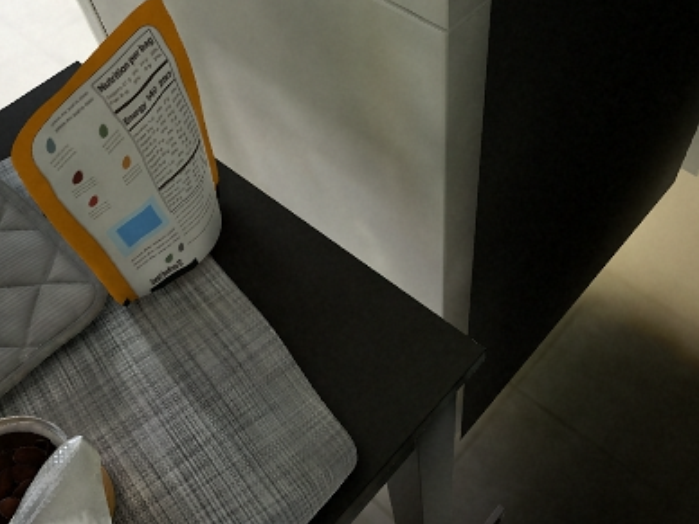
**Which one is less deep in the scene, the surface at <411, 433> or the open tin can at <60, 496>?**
Should be the open tin can at <60, 496>.

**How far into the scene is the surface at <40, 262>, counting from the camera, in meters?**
The camera is 0.566 m from the surface at <40, 262>.

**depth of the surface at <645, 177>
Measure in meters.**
I'd say 1.195 m.

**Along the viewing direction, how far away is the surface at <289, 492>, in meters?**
It's about 0.451 m away.

